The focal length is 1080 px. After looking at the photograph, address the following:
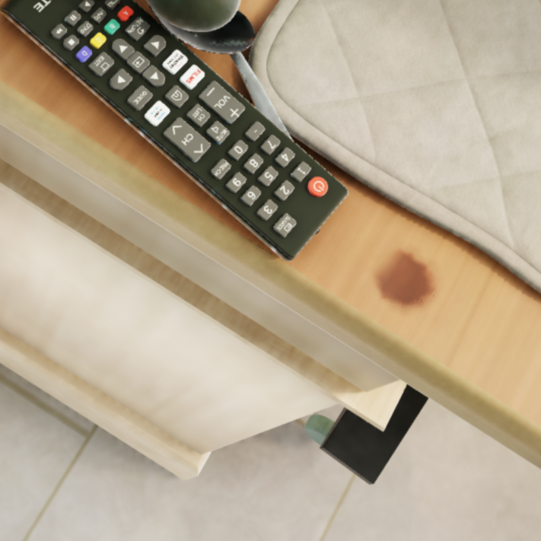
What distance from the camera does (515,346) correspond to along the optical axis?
0.509 metres

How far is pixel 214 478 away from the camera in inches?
53.15

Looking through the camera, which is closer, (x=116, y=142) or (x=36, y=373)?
(x=116, y=142)

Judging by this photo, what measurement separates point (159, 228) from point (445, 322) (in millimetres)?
247

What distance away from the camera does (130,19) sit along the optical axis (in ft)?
1.543

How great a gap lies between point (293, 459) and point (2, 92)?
3.209ft

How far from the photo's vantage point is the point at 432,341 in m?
0.499

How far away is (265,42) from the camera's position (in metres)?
0.505

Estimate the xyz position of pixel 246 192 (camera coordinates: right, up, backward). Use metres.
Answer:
(-0.010, 0.034, -0.465)

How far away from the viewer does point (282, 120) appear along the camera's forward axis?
0.498 metres

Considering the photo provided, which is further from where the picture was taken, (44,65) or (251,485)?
(251,485)

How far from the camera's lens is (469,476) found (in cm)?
145.2

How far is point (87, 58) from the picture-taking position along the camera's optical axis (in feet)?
1.514

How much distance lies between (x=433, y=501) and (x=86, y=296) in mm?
681

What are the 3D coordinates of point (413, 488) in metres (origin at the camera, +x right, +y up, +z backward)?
(0.182, -0.278, -1.425)

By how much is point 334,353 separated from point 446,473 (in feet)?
2.519
